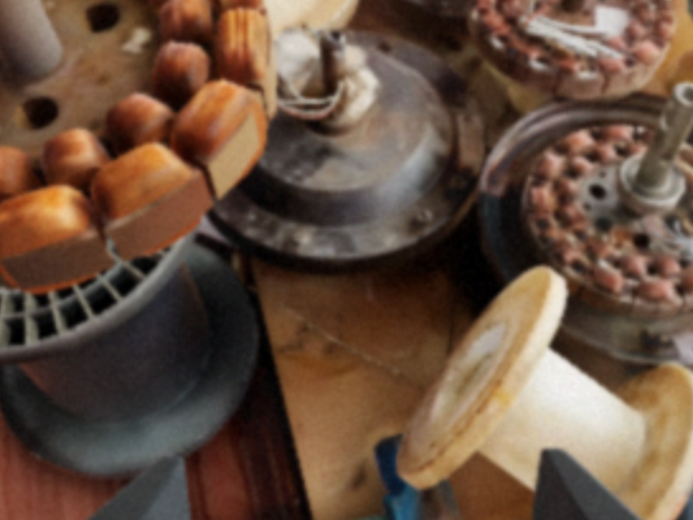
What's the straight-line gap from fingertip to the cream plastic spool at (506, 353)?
26.0 centimeters

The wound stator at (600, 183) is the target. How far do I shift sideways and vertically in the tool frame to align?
12.9 centimeters right, 10.9 centimeters down

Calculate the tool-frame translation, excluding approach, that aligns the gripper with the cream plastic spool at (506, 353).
5.8 centimeters right, 13.0 centimeters down

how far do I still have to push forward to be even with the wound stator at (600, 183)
35.5 centimeters

